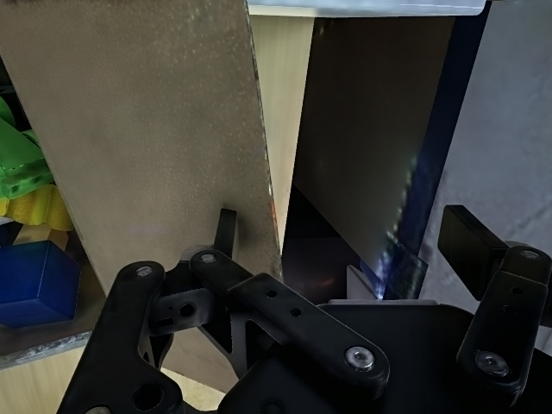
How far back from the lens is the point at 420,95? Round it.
56 centimeters.
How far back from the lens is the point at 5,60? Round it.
16 centimeters.
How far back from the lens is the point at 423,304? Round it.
10 centimeters.
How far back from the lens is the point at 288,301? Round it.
9 centimeters.
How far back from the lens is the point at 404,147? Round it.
61 centimeters.
